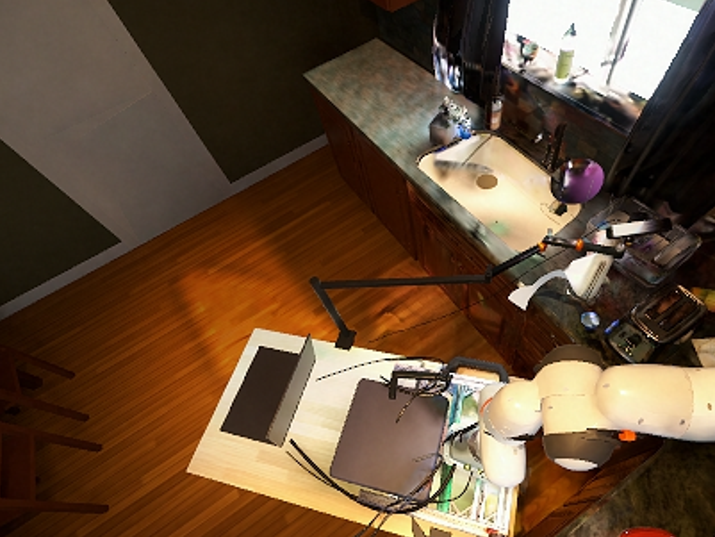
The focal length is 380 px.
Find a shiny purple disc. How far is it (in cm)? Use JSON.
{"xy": [575, 186], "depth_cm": 143.7}
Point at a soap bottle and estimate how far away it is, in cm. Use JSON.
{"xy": [566, 56], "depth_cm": 150.9}
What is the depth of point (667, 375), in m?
0.562
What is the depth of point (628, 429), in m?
0.588
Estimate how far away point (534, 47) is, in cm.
162.8
